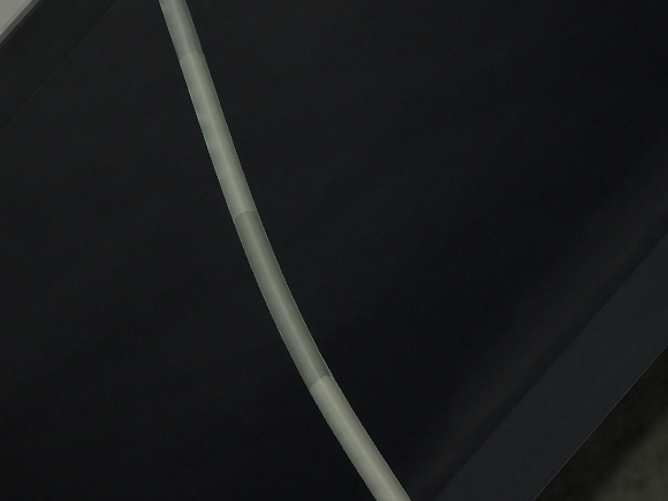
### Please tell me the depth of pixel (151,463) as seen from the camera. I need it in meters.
1.20

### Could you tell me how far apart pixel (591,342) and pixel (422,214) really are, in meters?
0.08

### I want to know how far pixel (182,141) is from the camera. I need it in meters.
1.27

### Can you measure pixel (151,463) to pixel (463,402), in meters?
0.11

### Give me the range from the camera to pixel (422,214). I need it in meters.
1.24

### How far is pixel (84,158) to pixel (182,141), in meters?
0.04

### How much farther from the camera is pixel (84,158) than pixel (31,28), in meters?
0.61

